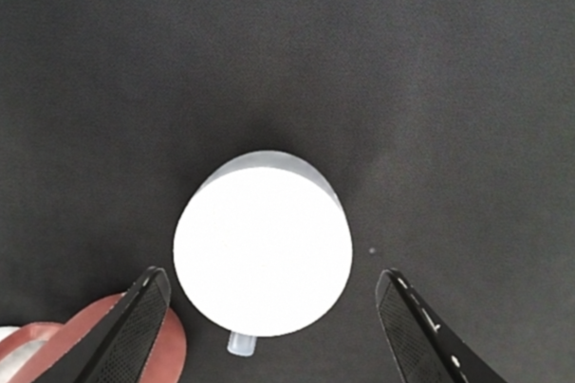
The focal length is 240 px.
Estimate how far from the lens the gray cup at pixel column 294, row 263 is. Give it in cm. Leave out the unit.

18

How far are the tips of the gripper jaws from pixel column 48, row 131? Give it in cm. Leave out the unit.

20

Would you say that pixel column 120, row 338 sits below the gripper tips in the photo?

Yes.

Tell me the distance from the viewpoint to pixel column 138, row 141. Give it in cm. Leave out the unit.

18

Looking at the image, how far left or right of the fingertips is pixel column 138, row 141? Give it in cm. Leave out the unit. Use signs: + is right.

-10

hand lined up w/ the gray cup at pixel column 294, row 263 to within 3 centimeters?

No.

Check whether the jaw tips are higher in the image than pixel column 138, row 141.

No.

